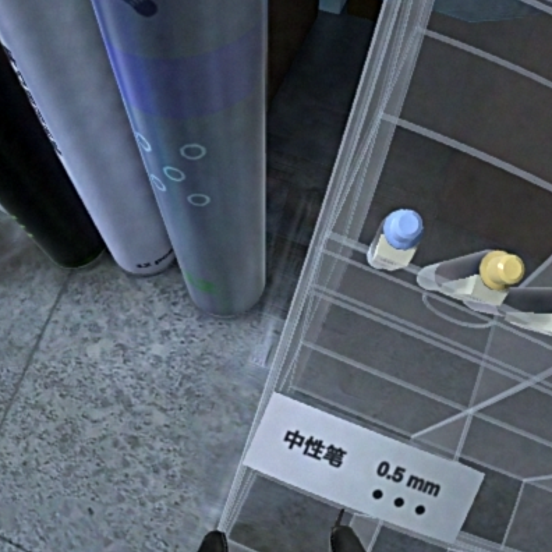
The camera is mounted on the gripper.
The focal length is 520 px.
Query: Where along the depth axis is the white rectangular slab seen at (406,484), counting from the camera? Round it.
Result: Approximately 16 cm
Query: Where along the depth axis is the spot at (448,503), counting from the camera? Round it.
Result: Approximately 15 cm
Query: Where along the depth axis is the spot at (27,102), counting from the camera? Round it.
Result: Approximately 29 cm
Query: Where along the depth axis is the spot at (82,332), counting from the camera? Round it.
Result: Approximately 42 cm
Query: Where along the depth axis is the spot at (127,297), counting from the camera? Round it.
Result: Approximately 44 cm
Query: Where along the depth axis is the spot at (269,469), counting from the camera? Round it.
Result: Approximately 16 cm
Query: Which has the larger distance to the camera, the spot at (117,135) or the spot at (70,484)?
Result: The spot at (70,484)
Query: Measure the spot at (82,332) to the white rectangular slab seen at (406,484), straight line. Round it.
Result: Approximately 34 cm
